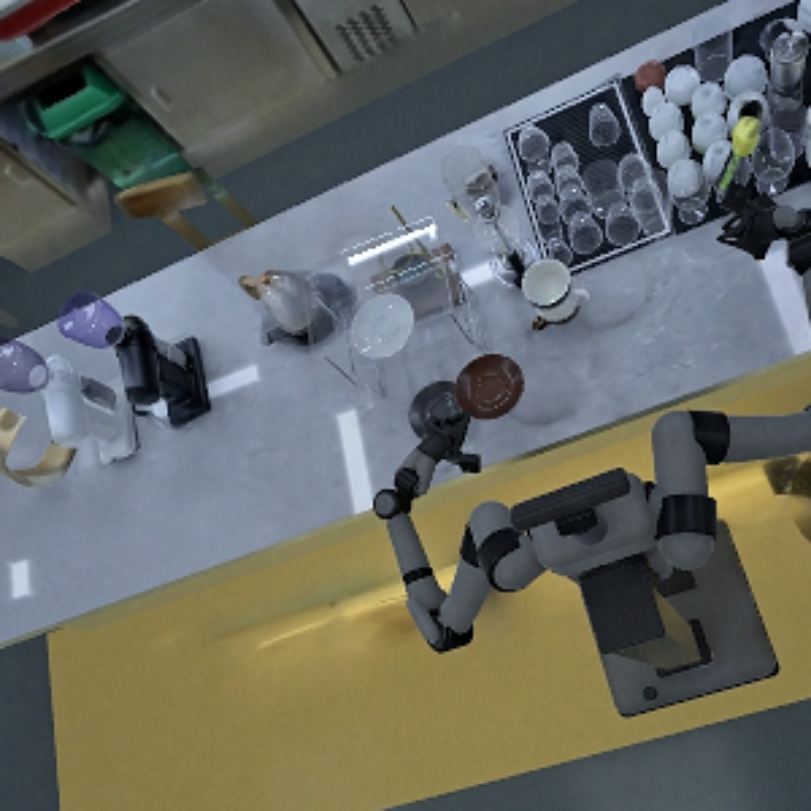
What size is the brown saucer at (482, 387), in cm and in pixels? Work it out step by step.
Actual span ≈ 15.5 cm
Edge pixels: (454, 386), (524, 386)
Span in pixels = 524 - 454 = 70 px
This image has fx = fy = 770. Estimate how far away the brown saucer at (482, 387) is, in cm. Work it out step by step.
Distance = focal length * actual span / span in pixels = 770 * 15.5 / 70 = 170.5 cm
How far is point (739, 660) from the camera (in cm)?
216.3
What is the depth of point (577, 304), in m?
1.699
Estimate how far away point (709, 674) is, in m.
2.179
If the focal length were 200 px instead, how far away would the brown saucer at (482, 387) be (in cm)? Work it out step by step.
Distance = focal length * actual span / span in pixels = 200 * 15.5 / 70 = 44.3 cm
